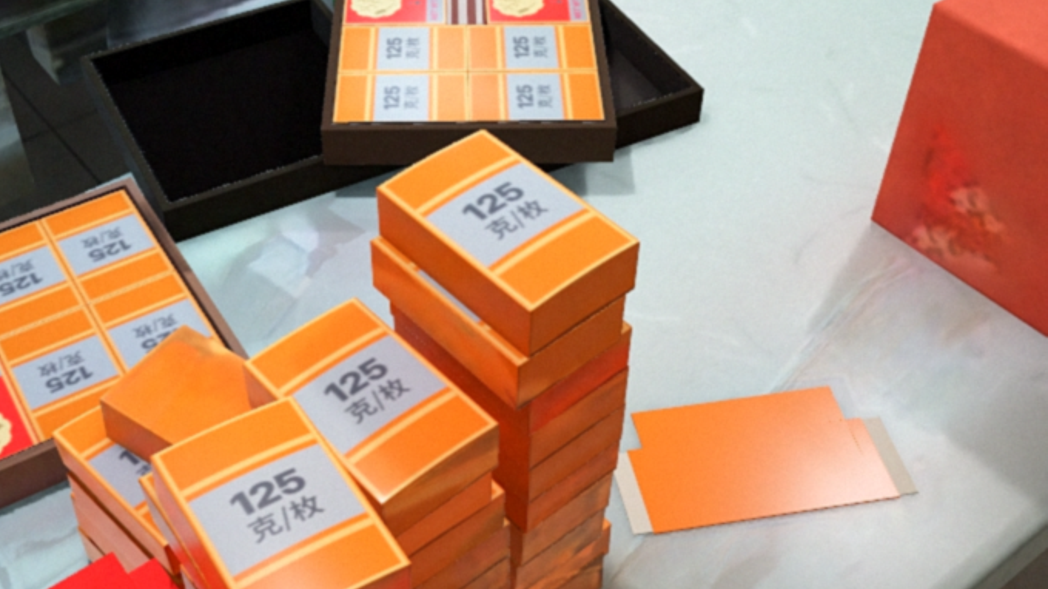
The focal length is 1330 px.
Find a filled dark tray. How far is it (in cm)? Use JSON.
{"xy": [335, 147], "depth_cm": 151.2}
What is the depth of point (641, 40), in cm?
170.7
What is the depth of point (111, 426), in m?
1.068
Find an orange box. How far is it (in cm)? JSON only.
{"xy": [410, 296], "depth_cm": 91.8}
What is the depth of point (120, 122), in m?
1.591
